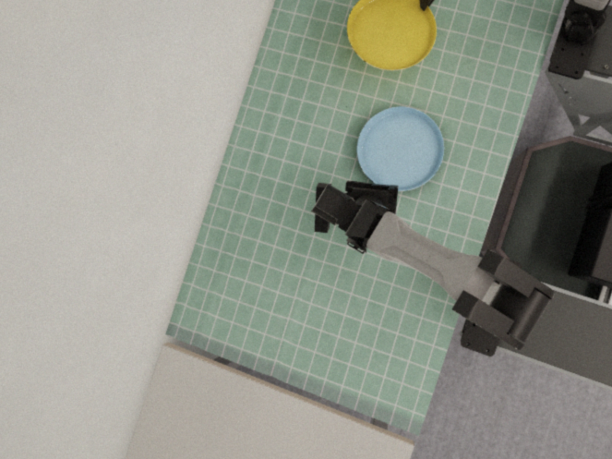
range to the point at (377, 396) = 43in
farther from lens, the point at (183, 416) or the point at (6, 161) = the point at (183, 416)
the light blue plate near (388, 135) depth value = 44in
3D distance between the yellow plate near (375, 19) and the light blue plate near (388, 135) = 9in
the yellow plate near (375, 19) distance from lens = 42in
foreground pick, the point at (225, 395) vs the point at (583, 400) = the point at (225, 395)
